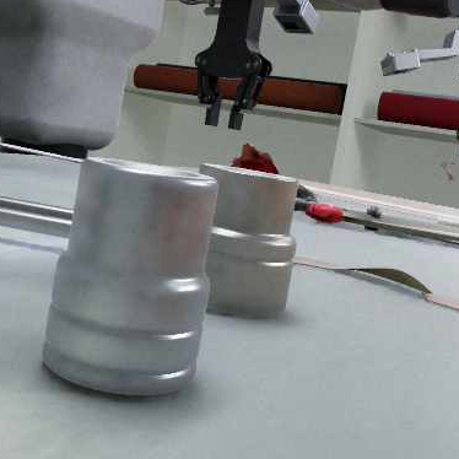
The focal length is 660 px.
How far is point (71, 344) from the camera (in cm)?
13.6
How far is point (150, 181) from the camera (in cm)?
13.4
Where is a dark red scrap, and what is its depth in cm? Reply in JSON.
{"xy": [248, 154], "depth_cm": 77.1}
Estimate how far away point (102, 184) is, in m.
0.136
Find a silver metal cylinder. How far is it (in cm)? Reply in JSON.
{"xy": [113, 302], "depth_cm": 13.3}
